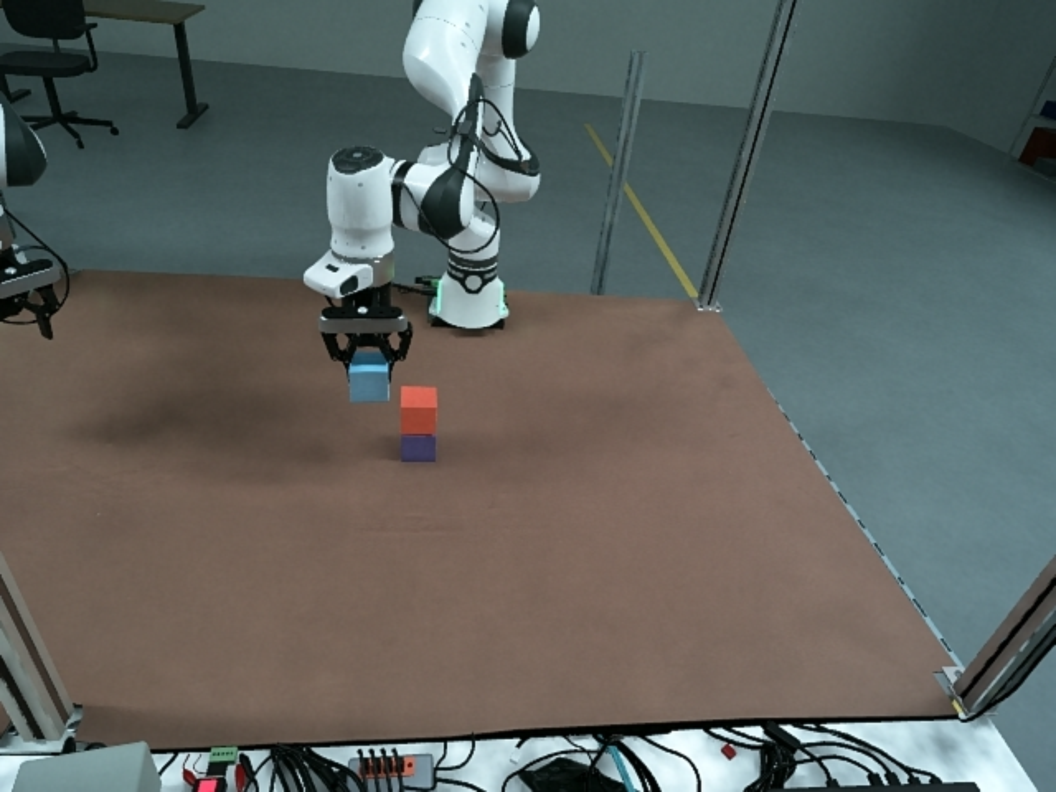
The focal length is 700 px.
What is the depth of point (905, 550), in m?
2.30
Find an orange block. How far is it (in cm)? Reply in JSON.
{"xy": [416, 398], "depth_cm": 120.2}
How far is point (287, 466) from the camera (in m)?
1.21
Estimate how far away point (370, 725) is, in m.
0.85
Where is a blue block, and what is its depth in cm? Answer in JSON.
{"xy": [360, 373], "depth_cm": 109.6}
